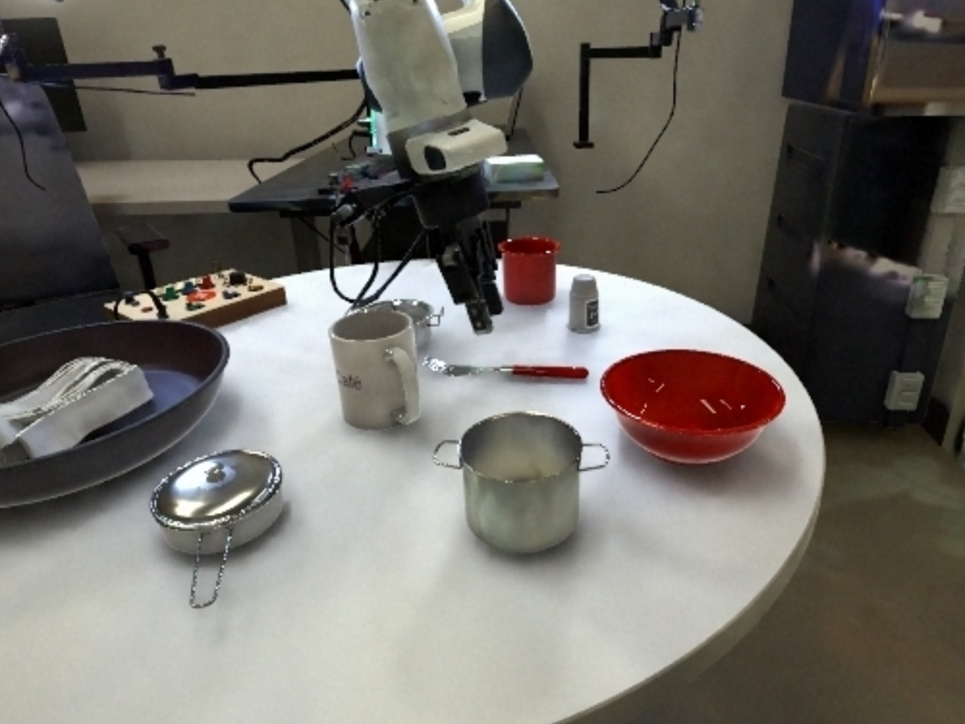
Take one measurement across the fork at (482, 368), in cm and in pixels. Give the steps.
Real size ≈ 18.9 cm
Edge pixels: (423, 364), (586, 376)
Apparent size = √((586 - 423)² + (376 - 364)²) = 163 px
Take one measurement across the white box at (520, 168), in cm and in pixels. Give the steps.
Real size ≈ 11.5 cm
Edge pixels: (484, 171), (543, 167)
Apparent size = √((543 - 484)² + (171 - 167)²) = 59 px
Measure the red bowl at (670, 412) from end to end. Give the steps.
Real size ≈ 14.5 cm
Edge pixels: (612, 407), (783, 407)
Apparent size = 783 - 612 = 171 px
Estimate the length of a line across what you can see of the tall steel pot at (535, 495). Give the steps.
Real size ≈ 11.0 cm
Edge pixels: (499, 415), (564, 538)
Apparent size = √((564 - 499)² + (538 - 415)²) = 139 px
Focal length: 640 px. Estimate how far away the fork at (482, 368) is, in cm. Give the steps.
Depth = focal length × real size / apparent size = 640 × 18.9 / 163 = 74.2 cm
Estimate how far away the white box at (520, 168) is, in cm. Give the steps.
Depth = focal length × real size / apparent size = 640 × 11.5 / 59 = 124.7 cm
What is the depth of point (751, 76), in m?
2.120
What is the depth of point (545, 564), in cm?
46.1
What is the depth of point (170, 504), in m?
0.483
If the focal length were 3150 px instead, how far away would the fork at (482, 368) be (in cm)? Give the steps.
Depth = focal length × real size / apparent size = 3150 × 18.9 / 163 = 365.2 cm
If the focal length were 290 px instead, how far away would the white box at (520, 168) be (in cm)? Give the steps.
Depth = focal length × real size / apparent size = 290 × 11.5 / 59 = 56.5 cm
